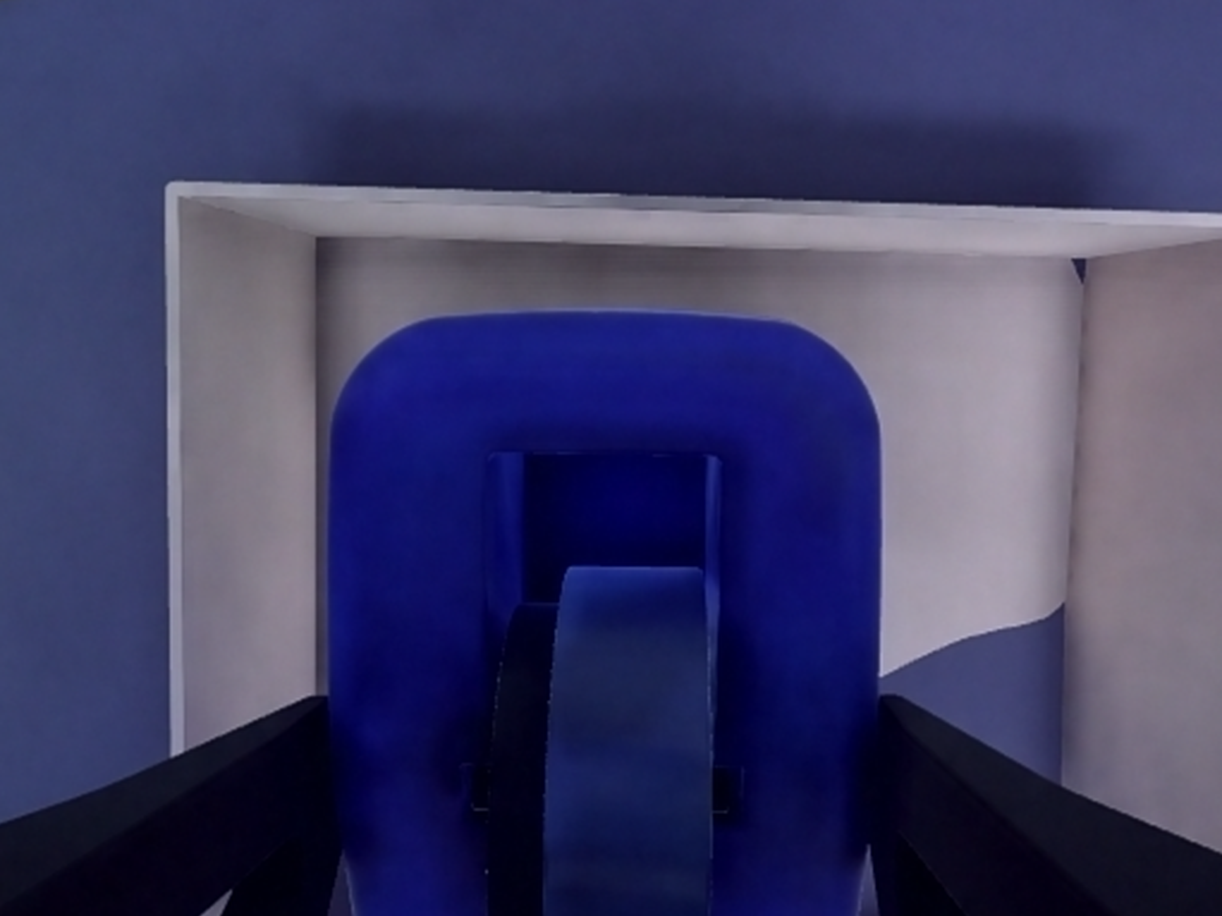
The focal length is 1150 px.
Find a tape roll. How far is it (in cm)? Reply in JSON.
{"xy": [601, 871], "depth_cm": 8.7}
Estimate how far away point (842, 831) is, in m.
0.109
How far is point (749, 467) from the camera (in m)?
0.101
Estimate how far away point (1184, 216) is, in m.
0.154
